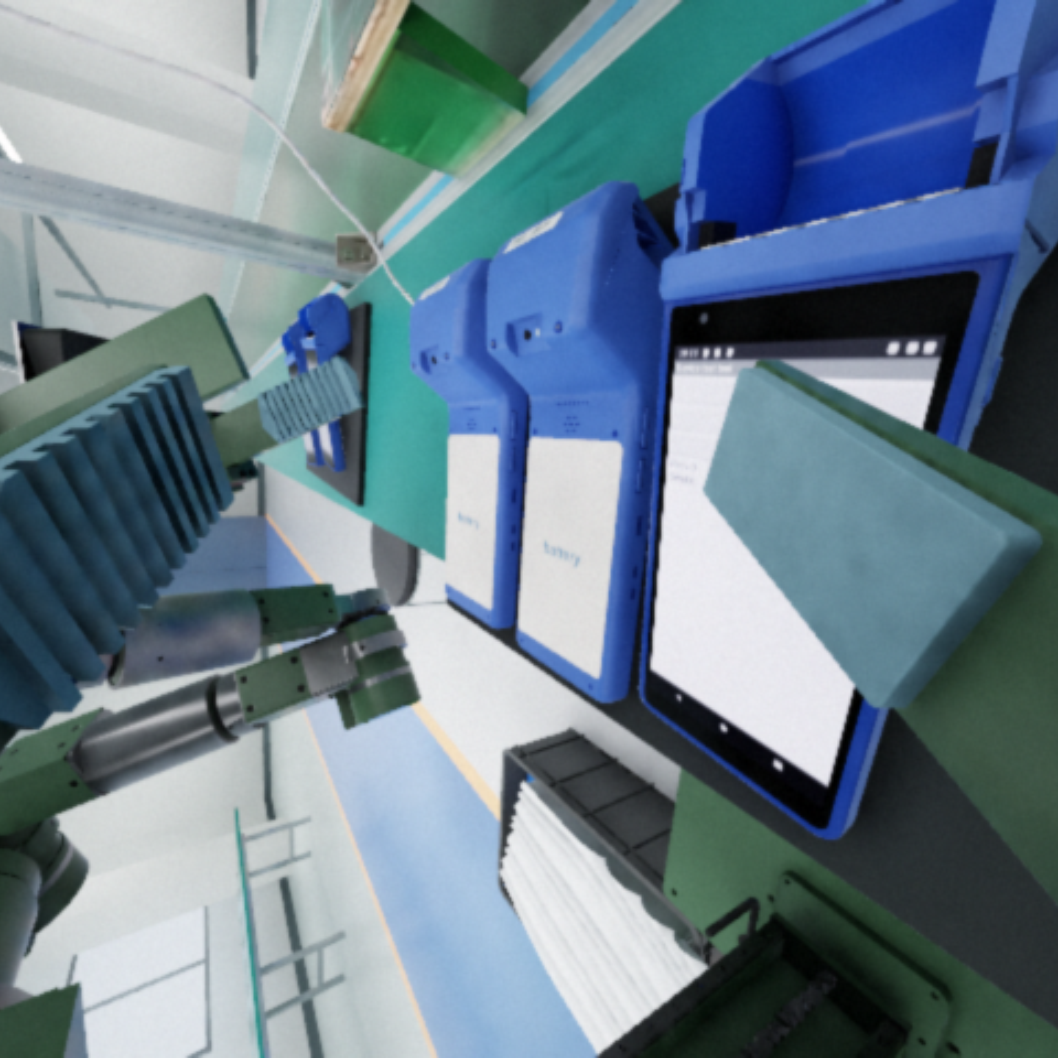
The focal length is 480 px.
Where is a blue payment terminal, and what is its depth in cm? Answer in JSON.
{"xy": [602, 247], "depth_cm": 18.0}
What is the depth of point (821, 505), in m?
0.058
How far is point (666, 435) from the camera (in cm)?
16.8
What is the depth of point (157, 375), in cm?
7.0
